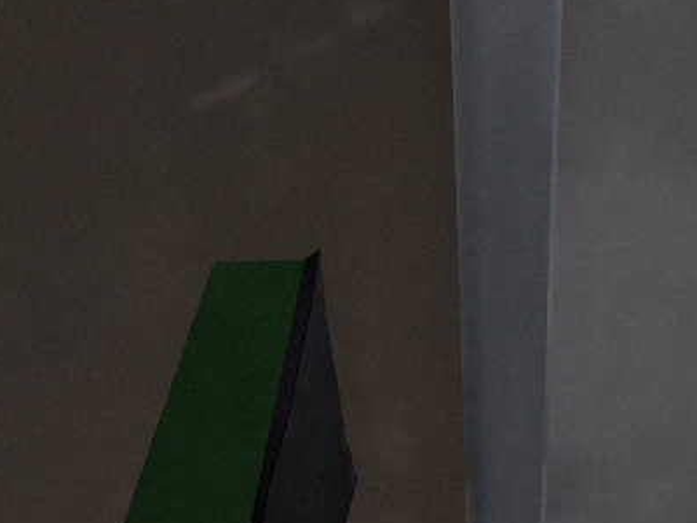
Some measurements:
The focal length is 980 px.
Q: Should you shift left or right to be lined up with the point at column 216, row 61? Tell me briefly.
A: Measured against the claw, the point at column 216, row 61 lies left.
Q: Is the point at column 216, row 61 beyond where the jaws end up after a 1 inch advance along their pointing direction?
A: Yes.
